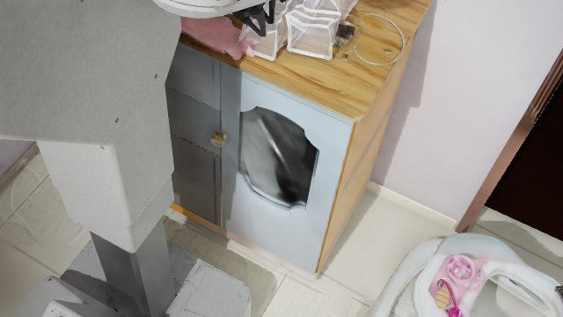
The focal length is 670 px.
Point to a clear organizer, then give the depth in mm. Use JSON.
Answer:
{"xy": [310, 28], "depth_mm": 1412}

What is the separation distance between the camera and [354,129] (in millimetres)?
1477

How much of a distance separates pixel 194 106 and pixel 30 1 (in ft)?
3.166

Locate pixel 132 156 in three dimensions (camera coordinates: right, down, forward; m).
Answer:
(-0.253, -0.004, 1.132)

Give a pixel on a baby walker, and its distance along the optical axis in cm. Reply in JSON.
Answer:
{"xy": [449, 256], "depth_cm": 187.4}

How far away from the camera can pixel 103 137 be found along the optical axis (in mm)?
1011

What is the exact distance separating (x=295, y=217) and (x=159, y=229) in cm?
47.1

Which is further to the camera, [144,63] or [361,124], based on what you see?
[361,124]

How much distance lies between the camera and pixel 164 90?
1132mm

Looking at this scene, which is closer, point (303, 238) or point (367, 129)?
point (367, 129)

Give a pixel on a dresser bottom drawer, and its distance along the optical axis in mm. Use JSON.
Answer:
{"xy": [186, 187], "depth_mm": 2040}

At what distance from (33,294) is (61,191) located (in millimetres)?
550

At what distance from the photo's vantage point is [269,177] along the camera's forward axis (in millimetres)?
1791

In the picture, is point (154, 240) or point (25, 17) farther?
point (154, 240)

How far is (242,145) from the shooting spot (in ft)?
5.713

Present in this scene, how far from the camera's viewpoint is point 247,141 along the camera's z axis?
1714 mm

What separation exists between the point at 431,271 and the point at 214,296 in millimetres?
610

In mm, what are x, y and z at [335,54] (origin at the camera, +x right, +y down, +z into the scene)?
(121, -233, 1492)

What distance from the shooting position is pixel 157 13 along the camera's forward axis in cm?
99.3

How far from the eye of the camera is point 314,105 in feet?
4.774
